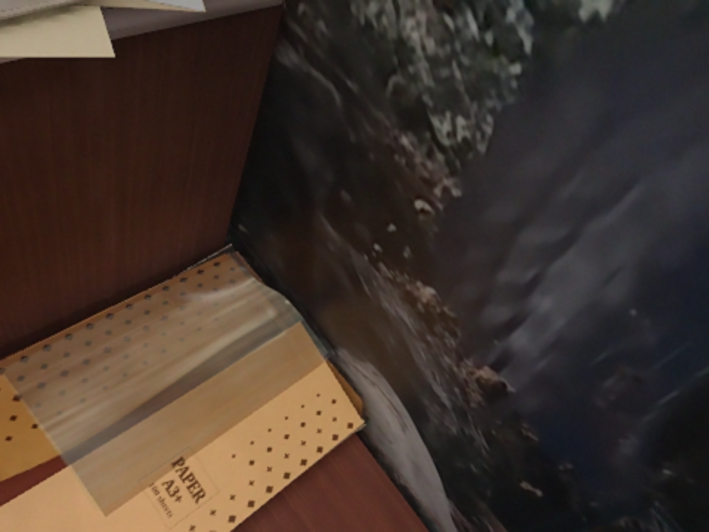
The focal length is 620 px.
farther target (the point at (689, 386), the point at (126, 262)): the point at (126, 262)
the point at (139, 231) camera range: 821 mm
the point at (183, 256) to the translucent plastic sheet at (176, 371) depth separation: 158 mm
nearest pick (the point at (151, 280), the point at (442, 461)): the point at (442, 461)
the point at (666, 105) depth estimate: 398 mm
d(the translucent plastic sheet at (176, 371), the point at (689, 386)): 587 mm
